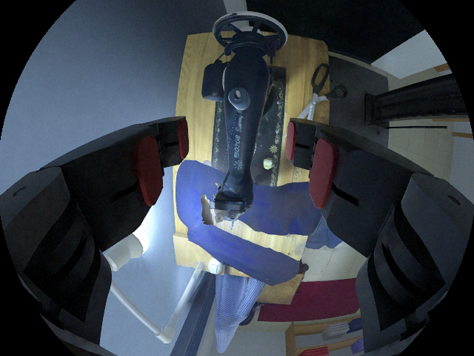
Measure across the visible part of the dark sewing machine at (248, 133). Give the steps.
Real span ~ 18.3 cm
Edges: (213, 134), (282, 133)
Span in pixels = sqrt((282 - 213)**2 + (134 - 133)**2) = 69 px
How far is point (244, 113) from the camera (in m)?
0.24
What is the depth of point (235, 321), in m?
0.52
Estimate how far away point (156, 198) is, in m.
0.08
